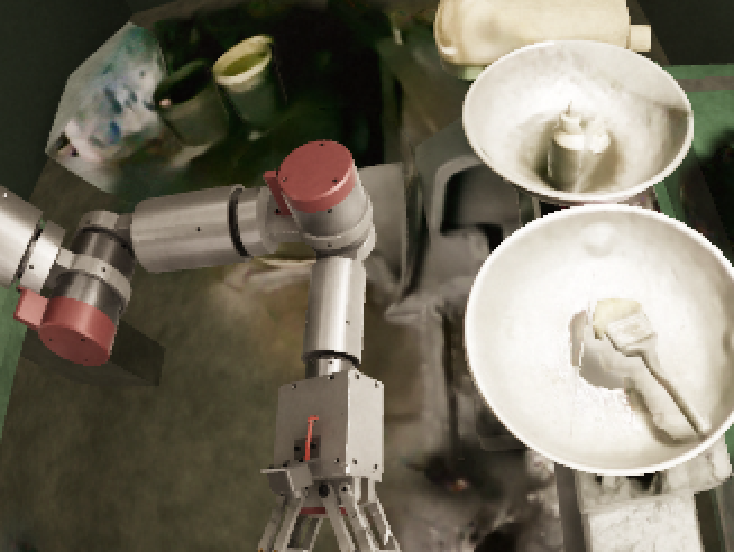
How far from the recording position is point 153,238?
19.24 inches

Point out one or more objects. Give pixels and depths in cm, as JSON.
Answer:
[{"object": "bottle", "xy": [573, 140], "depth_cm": 63.9}, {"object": "paint brush", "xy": [638, 342], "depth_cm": 55.0}, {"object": "bowl", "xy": [519, 124], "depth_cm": 78.4}]

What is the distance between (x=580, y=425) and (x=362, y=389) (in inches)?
10.87

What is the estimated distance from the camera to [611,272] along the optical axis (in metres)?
0.620

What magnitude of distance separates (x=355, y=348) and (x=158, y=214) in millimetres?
222

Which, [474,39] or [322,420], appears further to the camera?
[474,39]

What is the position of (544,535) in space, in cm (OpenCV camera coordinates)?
(41.8, 67.7, 125.0)

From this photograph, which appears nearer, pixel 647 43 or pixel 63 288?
pixel 63 288

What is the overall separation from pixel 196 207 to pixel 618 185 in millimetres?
544

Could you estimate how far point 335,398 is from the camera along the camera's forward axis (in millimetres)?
409

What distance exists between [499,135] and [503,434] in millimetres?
811

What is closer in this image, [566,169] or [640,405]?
[640,405]

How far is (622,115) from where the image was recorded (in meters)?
0.739

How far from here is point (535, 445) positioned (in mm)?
475

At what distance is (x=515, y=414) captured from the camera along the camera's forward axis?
0.541 m

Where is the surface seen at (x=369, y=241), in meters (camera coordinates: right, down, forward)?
(0.002, -0.032, 0.507)

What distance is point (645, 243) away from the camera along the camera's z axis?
591 mm

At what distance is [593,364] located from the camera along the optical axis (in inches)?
22.96
